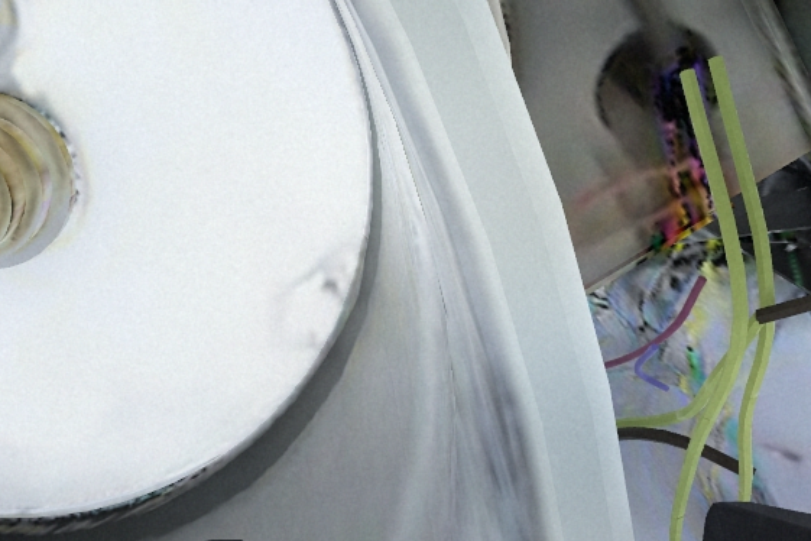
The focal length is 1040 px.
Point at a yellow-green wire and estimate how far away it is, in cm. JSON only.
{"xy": [723, 101], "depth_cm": 22.3}
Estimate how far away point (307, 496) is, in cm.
15.8
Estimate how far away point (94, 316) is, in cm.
20.7
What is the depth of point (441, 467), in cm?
9.0
